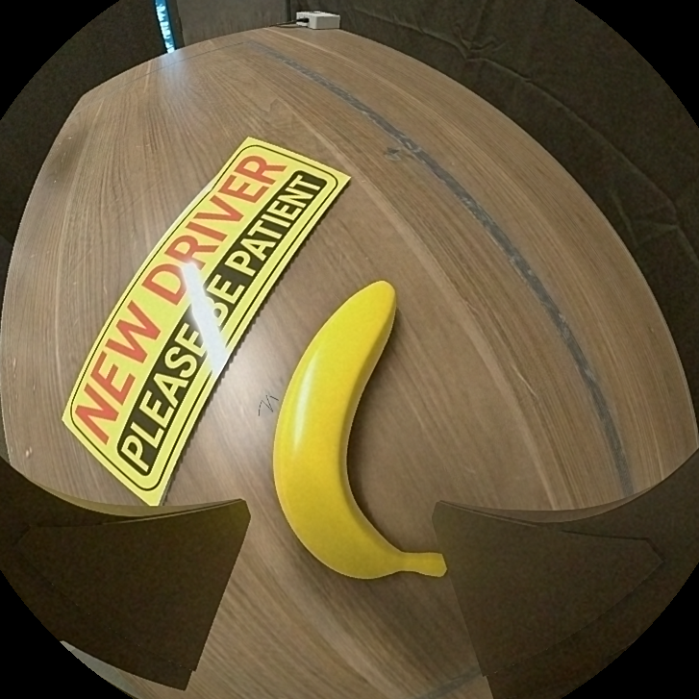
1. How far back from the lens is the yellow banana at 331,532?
In this image, the depth of the yellow banana at 331,532 is roughly 4.1 in.
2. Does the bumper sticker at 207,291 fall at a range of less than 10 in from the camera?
yes
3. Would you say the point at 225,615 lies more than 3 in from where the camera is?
yes
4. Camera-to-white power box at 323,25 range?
The depth of the white power box at 323,25 is 15.6 in.
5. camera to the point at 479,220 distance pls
From the viewpoint of this photo, the point at 479,220 is 8.1 in away.
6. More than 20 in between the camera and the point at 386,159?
no
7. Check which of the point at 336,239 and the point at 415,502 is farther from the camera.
For the point at 336,239 versus the point at 415,502, the deeper object is the point at 336,239.
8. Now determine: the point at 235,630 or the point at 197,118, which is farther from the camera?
As for the point at 235,630 and the point at 197,118, the farther away is the point at 197,118.
